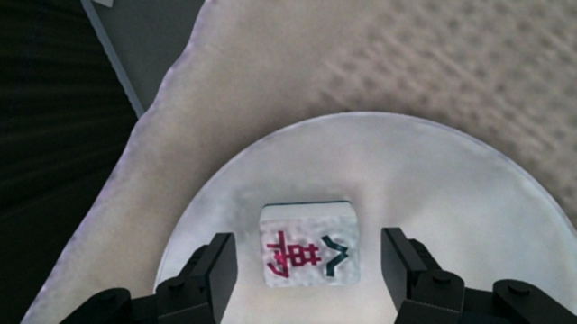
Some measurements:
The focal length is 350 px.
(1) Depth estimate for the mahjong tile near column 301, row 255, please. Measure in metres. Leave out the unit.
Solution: 0.15
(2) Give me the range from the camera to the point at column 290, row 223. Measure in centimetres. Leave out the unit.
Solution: 15
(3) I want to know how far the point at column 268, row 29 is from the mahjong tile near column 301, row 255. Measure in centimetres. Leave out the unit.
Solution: 10
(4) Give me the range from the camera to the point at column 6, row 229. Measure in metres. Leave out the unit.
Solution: 0.42
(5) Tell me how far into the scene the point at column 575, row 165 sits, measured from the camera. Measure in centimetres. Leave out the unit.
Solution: 16
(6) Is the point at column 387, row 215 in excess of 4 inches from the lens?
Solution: Yes.
